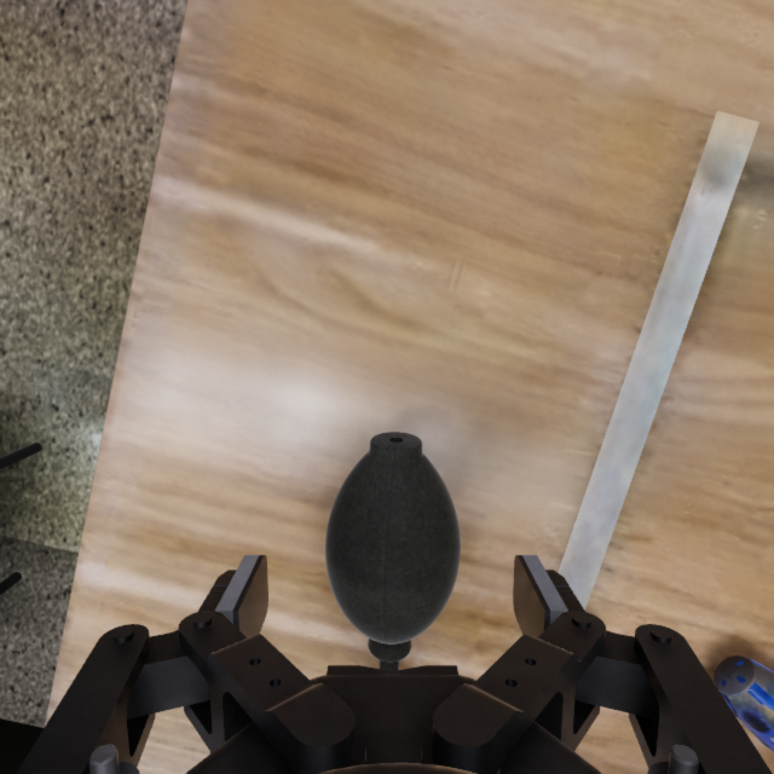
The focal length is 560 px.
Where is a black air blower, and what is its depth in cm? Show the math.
Position in the image: (394, 514)
Opposite edges: (325, 551), (460, 551)
Span in the image = 460 - 325 = 135 px
Real span: about 5.1 cm
Depth = focal length * real span / span in the image = 560 * 5.1 / 135 = 21.2 cm
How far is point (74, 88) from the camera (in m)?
1.029
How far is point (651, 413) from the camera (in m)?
0.245
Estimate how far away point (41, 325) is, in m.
1.101
